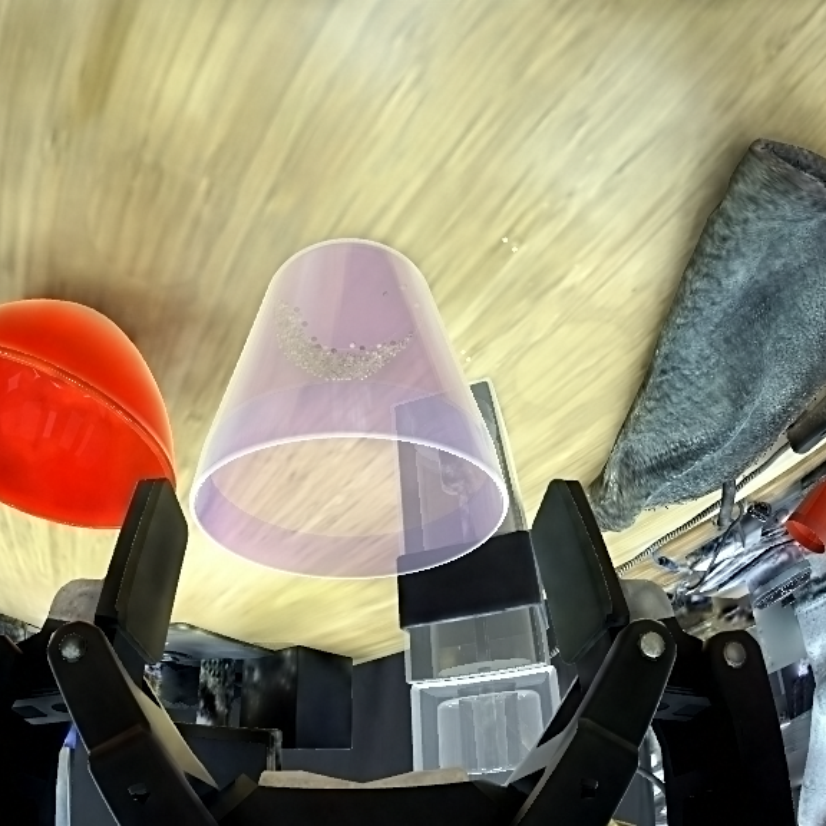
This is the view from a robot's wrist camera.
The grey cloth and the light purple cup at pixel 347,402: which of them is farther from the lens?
The grey cloth.
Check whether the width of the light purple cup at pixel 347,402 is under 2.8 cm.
Nope.
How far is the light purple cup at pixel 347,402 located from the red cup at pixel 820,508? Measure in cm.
About 69.0 cm.
